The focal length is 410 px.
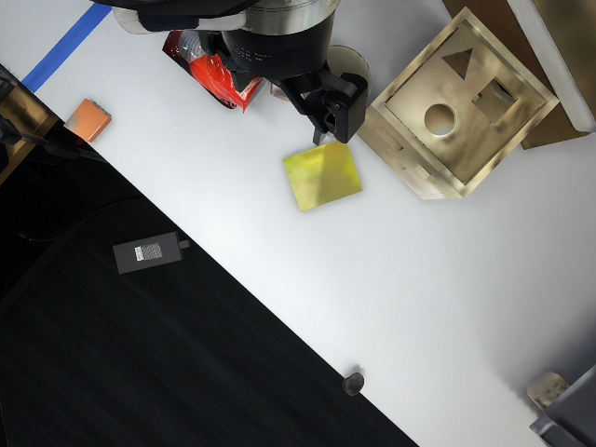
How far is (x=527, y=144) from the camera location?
55.8cm

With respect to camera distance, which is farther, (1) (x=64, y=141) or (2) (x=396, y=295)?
(1) (x=64, y=141)

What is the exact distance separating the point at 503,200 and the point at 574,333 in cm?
21.7

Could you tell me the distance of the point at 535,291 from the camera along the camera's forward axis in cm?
58.0

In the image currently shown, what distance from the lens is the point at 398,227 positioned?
1.881 feet

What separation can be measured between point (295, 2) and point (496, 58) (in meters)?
0.32

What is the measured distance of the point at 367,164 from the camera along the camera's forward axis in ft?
1.87

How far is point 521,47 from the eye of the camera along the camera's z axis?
18.51 inches

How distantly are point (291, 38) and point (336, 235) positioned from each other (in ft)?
1.19

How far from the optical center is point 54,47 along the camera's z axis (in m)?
0.56

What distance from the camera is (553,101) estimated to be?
16.86 inches

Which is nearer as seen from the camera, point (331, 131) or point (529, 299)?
point (331, 131)

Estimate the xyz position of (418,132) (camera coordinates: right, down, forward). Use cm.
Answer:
(12.8, -9.6, 43.4)

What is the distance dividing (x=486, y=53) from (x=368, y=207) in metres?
0.23

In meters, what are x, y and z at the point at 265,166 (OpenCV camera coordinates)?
(-0.045, -0.080, 0.567)

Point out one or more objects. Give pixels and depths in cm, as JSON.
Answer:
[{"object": "wooden shape sorter box", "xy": [394, 143], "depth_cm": 48.7}]

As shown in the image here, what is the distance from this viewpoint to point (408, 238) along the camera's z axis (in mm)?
574
